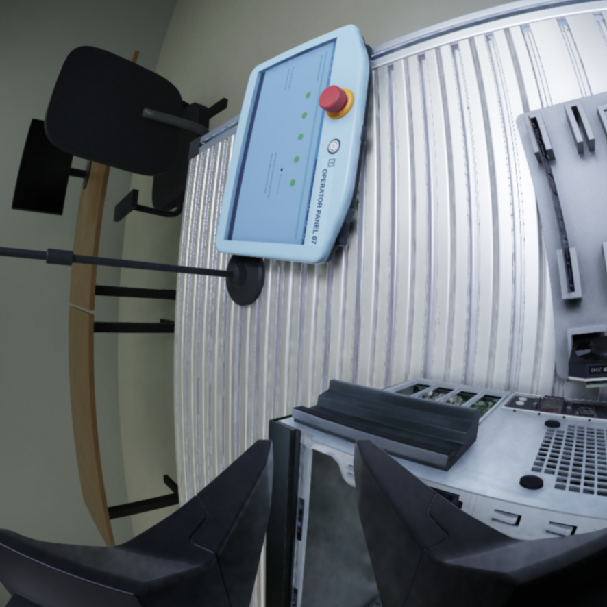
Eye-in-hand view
Q: what depth is the ram stick at (571, 277) at
1) 0.351 metres
2) 0.197 metres
A: 2)
Q: In this picture, how far from the camera is the touchscreen control panel at (308, 114)?
1) 1.821 metres
2) 0.379 metres
3) 3.988 metres
4) 0.831 metres
A: 2)
Q: Estimate how far the touchscreen control panel at (308, 114) lies from pixel (178, 96) in the physical scene.
1) 1.208 metres
2) 2.558 metres
3) 0.269 metres
4) 0.570 metres
A: 1)
Q: Which one is closer to the lens, pixel (492, 50) or pixel (278, 219), in this image?
1) pixel (278, 219)
2) pixel (492, 50)
A: 2)
Q: i need the depth for pixel (510, 275)
1) 0.056 metres
2) 0.026 metres
3) 0.120 metres
4) 0.254 metres
A: 4)
